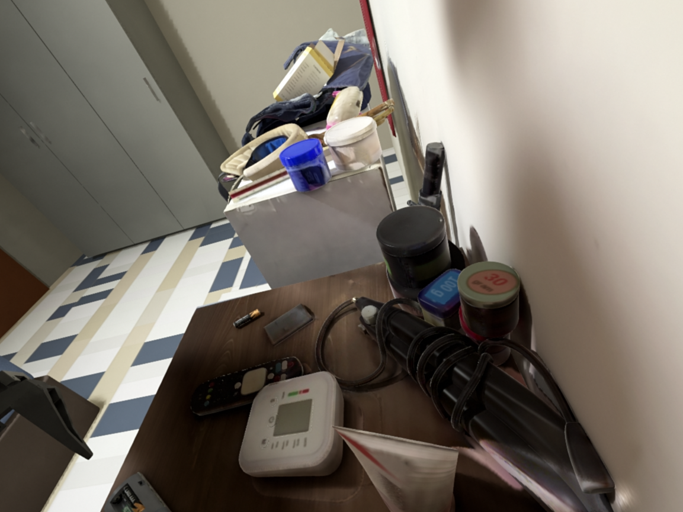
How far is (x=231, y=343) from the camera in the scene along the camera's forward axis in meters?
0.521

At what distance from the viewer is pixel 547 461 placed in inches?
9.60

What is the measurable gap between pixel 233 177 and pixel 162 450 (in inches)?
20.86

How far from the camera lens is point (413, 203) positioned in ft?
1.808

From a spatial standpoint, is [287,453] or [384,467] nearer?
[384,467]

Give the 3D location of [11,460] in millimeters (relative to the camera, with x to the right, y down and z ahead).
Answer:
(-1216, 755, 1268)

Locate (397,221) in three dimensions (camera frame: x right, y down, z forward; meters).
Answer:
(0.071, -0.043, 0.420)

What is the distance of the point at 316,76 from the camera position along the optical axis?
33.80 inches

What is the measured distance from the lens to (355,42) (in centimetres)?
100.6

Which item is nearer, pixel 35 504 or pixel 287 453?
pixel 287 453

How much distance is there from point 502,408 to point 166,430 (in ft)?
1.334

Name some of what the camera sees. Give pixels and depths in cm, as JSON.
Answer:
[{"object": "black tripod stand", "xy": [432, 153], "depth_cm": 48.9}, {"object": "black hair straightener", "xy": [433, 354], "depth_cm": 33.8}, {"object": "white blood pressure monitor", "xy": [316, 449], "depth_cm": 30.9}]

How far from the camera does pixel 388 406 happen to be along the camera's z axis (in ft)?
1.189

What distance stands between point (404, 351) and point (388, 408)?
6.3 cm

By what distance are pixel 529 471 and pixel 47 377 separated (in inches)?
73.60

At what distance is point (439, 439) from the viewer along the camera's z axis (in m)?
0.320

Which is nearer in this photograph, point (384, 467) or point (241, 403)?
point (384, 467)

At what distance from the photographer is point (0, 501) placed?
1.212m
